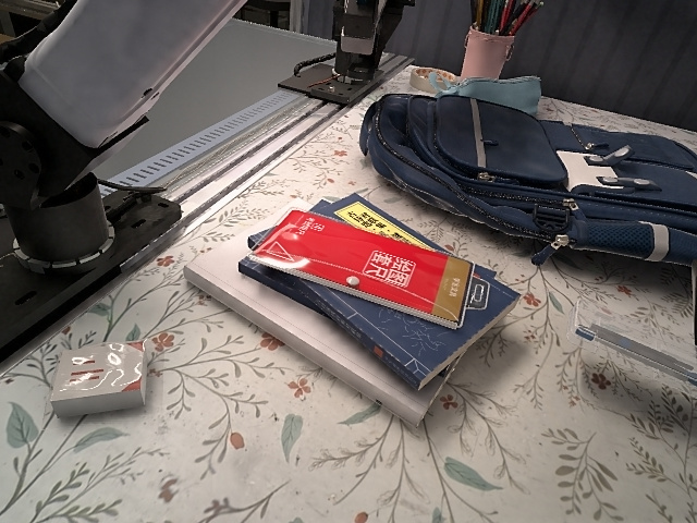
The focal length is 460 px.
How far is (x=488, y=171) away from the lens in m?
0.486

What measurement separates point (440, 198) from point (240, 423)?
308 millimetres

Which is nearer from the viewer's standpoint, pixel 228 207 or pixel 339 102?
pixel 228 207

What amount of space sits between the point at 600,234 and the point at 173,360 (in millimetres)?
385

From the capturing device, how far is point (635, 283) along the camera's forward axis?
0.459 metres

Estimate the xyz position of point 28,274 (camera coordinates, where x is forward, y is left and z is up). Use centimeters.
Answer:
(33.4, 23.8, -0.9)

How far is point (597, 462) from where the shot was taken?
0.296m

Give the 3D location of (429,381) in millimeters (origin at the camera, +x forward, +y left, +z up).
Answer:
(308, -55, -81)

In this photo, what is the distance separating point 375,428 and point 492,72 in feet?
2.552

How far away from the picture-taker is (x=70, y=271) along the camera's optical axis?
33.7 centimetres

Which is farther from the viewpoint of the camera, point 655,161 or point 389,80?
point 389,80

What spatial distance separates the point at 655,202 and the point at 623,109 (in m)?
0.617

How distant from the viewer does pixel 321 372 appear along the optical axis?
32.2 centimetres

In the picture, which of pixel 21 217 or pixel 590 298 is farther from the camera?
pixel 590 298

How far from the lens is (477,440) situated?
296 millimetres

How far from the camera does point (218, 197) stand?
0.504 metres

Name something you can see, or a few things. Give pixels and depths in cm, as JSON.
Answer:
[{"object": "navy blue backpack", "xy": [503, 148], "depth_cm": 54.7}, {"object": "dark blue book", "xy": [398, 348], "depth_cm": 30.0}, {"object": "pink pen holder cup", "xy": [492, 55], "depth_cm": 84.1}, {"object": "small white box", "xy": [96, 371], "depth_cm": 27.3}]

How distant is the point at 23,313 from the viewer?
0.306 m
